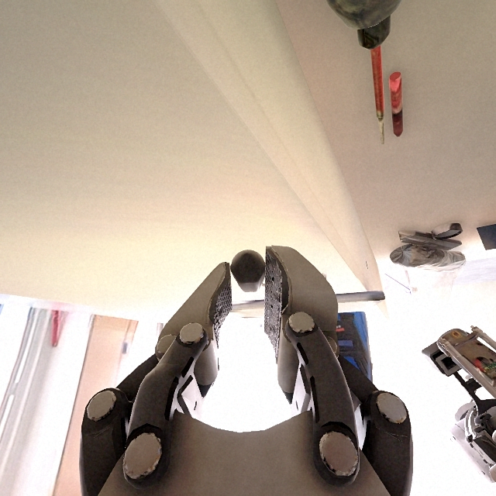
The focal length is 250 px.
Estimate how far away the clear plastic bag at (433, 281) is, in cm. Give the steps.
Physical span ≈ 11.5 cm
Edge pixels: (410, 292), (464, 268)
Apparent span = √((464 − 410)² + (292 − 268)²) = 59 px
Depth = focal length × physical span ÷ apparent span = 250 × 11.5 ÷ 59 = 48.7 cm
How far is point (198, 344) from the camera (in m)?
0.081
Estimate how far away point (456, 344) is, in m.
0.315
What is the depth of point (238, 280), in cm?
12.8
